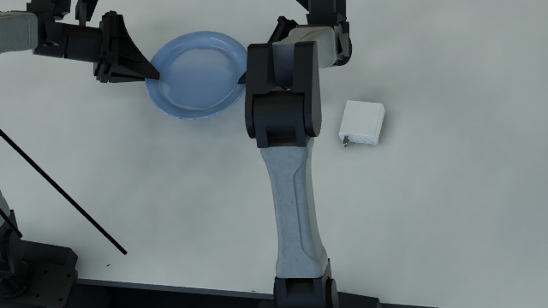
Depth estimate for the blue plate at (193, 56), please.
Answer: That's 233cm.
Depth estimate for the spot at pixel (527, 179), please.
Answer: 214cm from the camera.
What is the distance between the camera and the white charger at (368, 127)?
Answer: About 221cm from the camera.
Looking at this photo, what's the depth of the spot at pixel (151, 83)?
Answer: Around 230cm.
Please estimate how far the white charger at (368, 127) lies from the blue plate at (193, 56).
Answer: 33cm
